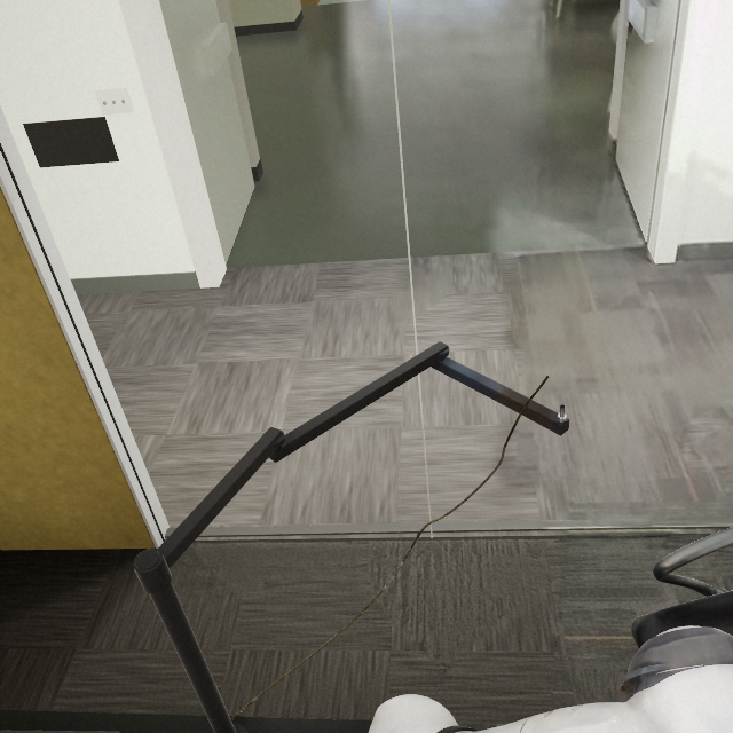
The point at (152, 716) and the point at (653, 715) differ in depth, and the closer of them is the point at (653, 715).
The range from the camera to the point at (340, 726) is 1.24 metres.
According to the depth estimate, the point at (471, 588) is 2.36 metres from the camera.
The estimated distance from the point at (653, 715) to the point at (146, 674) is 1.95 metres.
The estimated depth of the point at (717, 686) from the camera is 0.64 metres.
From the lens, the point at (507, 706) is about 2.05 metres away.
